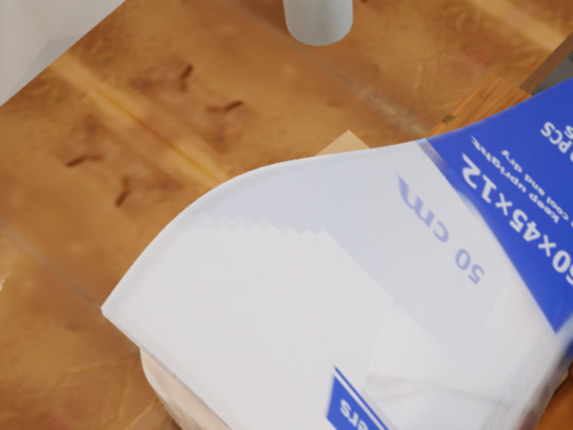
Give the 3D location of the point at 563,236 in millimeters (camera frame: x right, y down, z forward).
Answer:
(205, 16, 1220)

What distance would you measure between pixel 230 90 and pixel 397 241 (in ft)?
2.771

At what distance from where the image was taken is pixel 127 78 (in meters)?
2.028

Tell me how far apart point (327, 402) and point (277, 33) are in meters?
1.016

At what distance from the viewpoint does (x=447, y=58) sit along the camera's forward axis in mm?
2008

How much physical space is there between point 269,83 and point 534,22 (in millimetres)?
337

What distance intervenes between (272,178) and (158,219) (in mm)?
684

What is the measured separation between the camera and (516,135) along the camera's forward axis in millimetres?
1266

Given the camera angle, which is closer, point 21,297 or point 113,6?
point 21,297

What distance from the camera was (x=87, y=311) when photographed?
1833mm

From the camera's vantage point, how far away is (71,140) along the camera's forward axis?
6.487 ft

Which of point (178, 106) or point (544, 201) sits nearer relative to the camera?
point (544, 201)

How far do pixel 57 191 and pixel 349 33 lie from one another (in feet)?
1.359

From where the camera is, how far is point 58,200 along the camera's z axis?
1926 mm

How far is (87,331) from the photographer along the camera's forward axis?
71.58 inches

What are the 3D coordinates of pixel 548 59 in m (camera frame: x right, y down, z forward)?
(0.319, -0.189, 2.004)

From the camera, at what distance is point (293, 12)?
6.571 feet

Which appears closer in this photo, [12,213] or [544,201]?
[544,201]

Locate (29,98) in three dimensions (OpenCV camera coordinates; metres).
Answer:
(-0.316, -0.144, 2.021)

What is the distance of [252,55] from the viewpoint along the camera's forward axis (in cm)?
203.5

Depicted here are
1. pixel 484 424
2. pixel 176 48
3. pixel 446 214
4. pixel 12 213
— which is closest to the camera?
pixel 484 424

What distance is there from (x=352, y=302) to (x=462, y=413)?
10.9 centimetres

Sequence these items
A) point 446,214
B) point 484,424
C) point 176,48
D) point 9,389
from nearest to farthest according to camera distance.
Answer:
point 484,424
point 446,214
point 9,389
point 176,48
